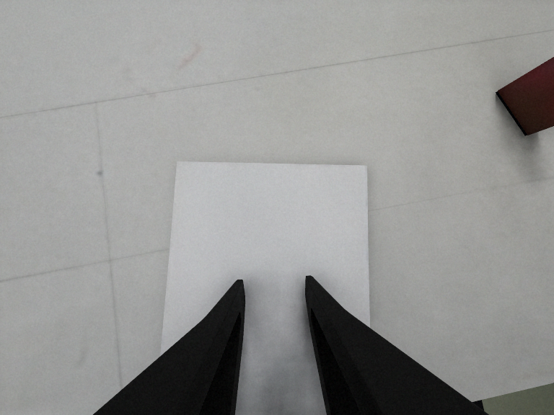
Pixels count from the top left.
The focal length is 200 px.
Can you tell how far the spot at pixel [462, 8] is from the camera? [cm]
12.9
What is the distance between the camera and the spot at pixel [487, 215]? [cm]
11.6
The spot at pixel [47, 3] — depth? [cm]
12.2
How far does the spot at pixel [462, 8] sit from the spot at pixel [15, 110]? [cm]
27.6
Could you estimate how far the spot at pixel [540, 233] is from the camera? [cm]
11.6
